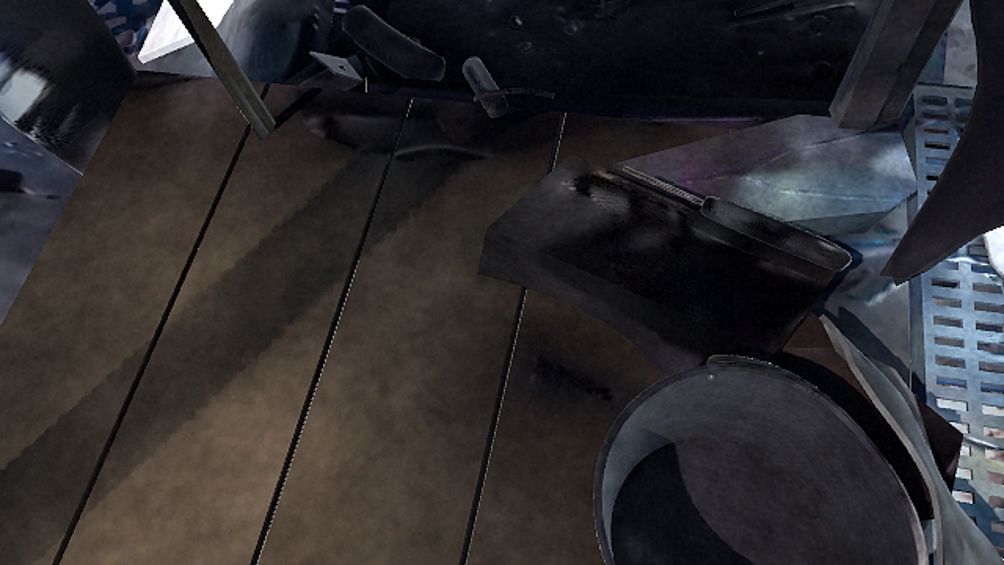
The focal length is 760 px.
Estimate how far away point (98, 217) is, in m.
0.852
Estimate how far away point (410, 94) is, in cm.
100.2
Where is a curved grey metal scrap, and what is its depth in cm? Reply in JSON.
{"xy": [887, 382], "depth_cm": 55.2}
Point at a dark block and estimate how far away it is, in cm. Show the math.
Location: (600, 250)
Endpoints: (507, 210), (783, 340)
Size in pixels = √((783 − 507)² + (340 − 210)²) = 305 px
Actual size ≈ 26.2 cm
Distance from the camera = focal length × actual size ÷ size in pixels = 760 × 26.2 ÷ 305 = 65.3 cm
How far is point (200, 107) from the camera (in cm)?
91.2
